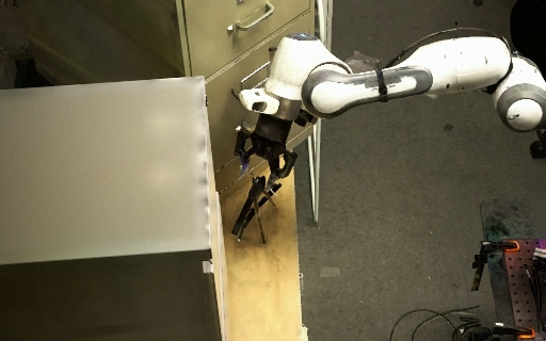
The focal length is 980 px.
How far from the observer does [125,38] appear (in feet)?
7.035

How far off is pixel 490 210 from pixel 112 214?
52.43 inches

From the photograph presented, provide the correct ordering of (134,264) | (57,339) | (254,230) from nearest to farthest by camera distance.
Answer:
(134,264)
(57,339)
(254,230)

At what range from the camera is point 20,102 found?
1715mm

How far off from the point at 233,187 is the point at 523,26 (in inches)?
59.95

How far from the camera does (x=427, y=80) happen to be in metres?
1.956

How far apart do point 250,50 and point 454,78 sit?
45.3cm

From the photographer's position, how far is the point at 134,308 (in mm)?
1625

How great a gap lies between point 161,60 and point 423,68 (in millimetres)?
548

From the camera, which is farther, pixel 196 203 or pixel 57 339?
pixel 57 339

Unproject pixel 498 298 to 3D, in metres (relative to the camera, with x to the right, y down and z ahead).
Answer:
(0.558, 0.318, 2.425)

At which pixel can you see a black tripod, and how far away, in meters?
(257, 182), 2.160 meters

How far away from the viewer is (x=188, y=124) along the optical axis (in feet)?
5.493

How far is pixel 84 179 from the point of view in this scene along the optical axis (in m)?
1.602

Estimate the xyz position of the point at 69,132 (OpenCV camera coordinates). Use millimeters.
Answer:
(-346, -64, 1668)

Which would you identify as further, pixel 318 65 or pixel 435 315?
pixel 435 315

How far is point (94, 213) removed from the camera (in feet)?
5.111

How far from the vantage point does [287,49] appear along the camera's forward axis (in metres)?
2.027
